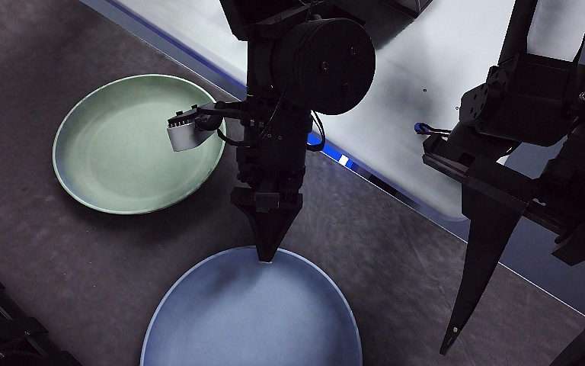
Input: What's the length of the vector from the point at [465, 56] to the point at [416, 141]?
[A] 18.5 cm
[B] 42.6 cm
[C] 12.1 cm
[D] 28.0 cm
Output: A
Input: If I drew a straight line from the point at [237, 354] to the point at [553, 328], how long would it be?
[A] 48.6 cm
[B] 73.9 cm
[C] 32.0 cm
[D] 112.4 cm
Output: C
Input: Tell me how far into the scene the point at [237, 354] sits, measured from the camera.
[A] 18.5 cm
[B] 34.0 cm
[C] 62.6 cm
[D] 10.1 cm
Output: B
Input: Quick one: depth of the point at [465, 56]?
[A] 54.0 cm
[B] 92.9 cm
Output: A
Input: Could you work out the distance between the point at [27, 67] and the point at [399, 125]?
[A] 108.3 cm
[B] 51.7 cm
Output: B
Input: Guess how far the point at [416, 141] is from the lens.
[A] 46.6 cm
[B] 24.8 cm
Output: A
